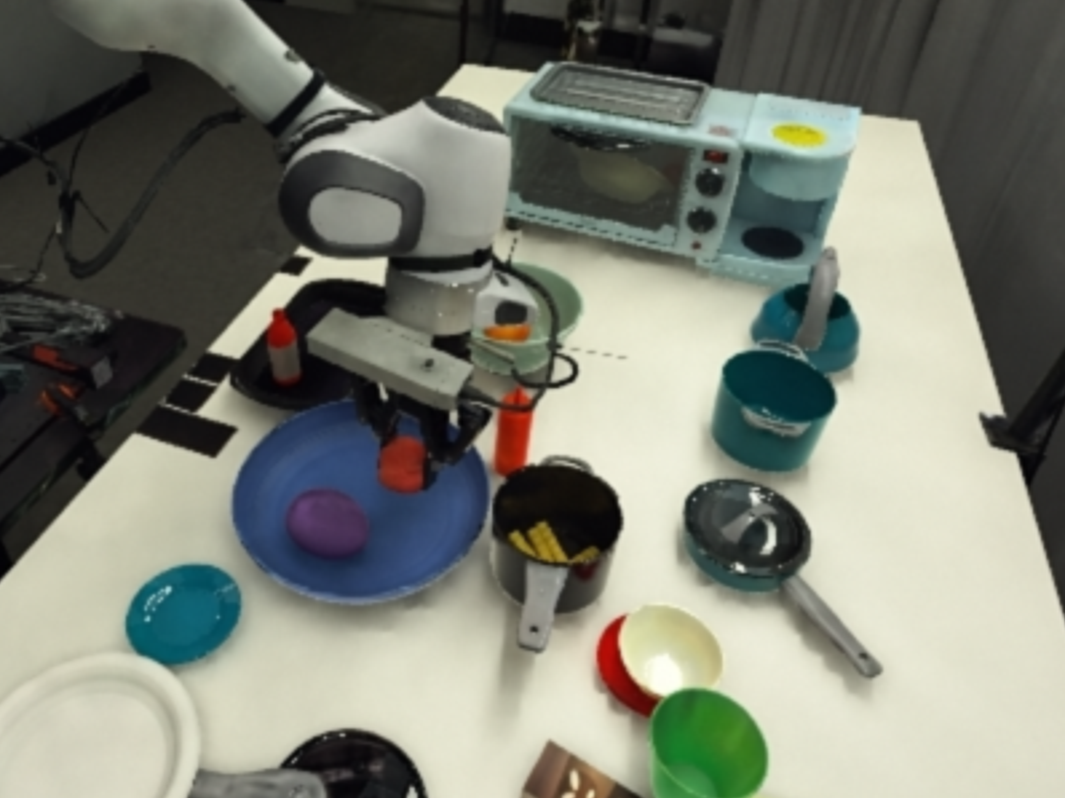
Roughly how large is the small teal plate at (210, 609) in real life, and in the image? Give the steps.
True size ≈ 9.9 cm
Opposite edges: (126, 614), (240, 614)
Size in pixels = 240 − 126 = 114 px
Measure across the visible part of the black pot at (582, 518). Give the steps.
True size ≈ 10.6 cm
Opposite edges: (492, 554), (614, 554)
Size in pixels = 614 − 492 = 122 px
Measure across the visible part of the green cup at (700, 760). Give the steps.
True size ≈ 8.3 cm
Opposite edges: (650, 760), (767, 760)
Size in pixels = 767 − 650 = 117 px
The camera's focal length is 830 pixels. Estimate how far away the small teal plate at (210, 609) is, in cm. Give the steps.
Depth = focal length × true size / size in pixels = 830 × 9.9 / 114 = 72.1 cm
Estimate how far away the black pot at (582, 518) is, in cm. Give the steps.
Depth = focal length × true size / size in pixels = 830 × 10.6 / 122 = 72.1 cm
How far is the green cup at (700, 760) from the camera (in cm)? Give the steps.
Depth = focal length × true size / size in pixels = 830 × 8.3 / 117 = 58.9 cm
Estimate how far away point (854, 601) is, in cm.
74.3
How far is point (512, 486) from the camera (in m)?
0.762
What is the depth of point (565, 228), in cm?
127.0
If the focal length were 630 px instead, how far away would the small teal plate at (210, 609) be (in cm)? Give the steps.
Depth = focal length × true size / size in pixels = 630 × 9.9 / 114 = 54.7 cm
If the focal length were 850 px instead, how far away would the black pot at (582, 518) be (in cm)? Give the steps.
Depth = focal length × true size / size in pixels = 850 × 10.6 / 122 = 73.9 cm
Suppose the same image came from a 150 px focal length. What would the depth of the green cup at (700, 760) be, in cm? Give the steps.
Depth = focal length × true size / size in pixels = 150 × 8.3 / 117 = 10.6 cm
